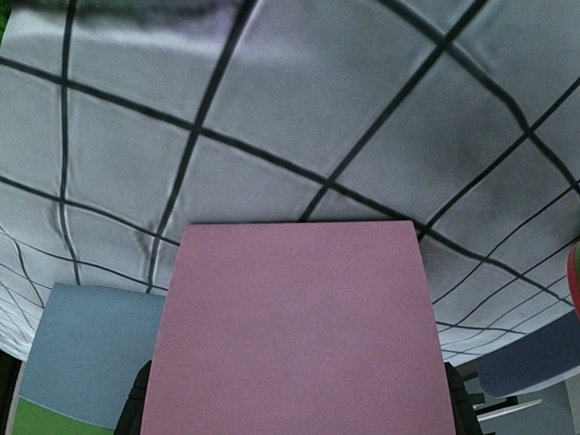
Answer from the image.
(1) Please report the distance between the lens and the pink cube at (280, 366).
Solution: The pink cube at (280, 366) sits about 2.5 inches away.
(2) distance camera the surface at (6, 406)
Solution: About 17.8 inches.
(3) depth of the surface at (435, 251)
Solution: Depth: 4.0 inches.
(4) Please determine whether the surface at (286, 372) is closer to the camera than the surface at (69, 294). Answer yes or no.
Solution: Yes.
(5) How far is the pink cube at (280, 366) away from the surface at (138, 73)?
Solution: I get 2.9 inches.
(6) What depth does the camera see the surface at (158, 364) at?
Solution: Looks like 2.6 inches.
